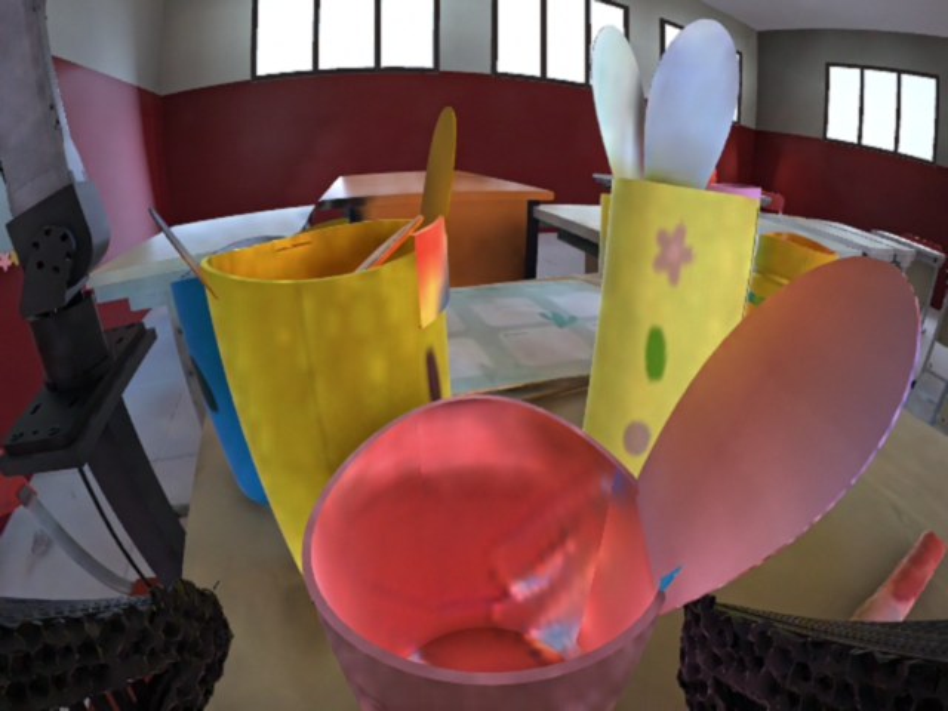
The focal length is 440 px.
1. How far left or right should I steer the arm to line up with the pink cup at (464, 516)?
right by 3 mm
2. How far apart are the jaw tips and the bright yellow cup at (301, 305)?
A: 37 mm B: 19 mm C: 73 mm
C
3. How far does the hand need to go straight ahead to be even with the surface at (916, 560)?
A: 39 mm B: 24 mm
A
